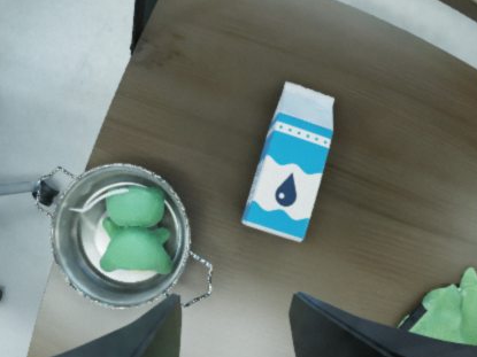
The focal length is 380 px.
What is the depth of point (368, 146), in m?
0.279
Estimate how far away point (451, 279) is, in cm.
26.9
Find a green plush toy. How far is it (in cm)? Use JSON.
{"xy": [144, 209], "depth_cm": 24.6}
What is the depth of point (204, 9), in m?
0.290
